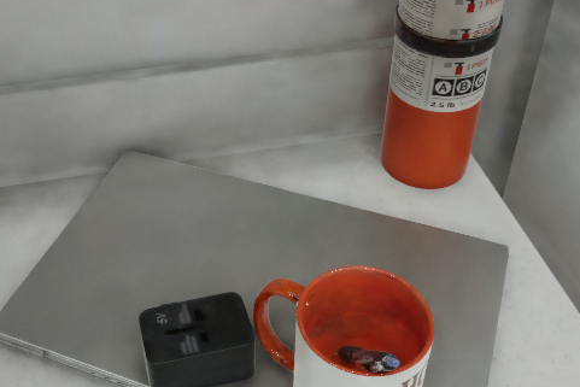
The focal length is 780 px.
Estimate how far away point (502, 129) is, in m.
0.85
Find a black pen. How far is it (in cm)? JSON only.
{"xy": [384, 358], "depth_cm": 42.6}
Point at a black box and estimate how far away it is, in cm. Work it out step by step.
Location: (211, 345)
Edges: (143, 355), (254, 333)
Size in the image = √((254 - 143)² + (355 - 333)²) = 113 px
Physical size ≈ 7.7 cm
Depth = focal length · physical size / size in the image = 780 · 7.7 / 113 = 53.2 cm
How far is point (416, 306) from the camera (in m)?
0.49
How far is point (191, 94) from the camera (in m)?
0.73
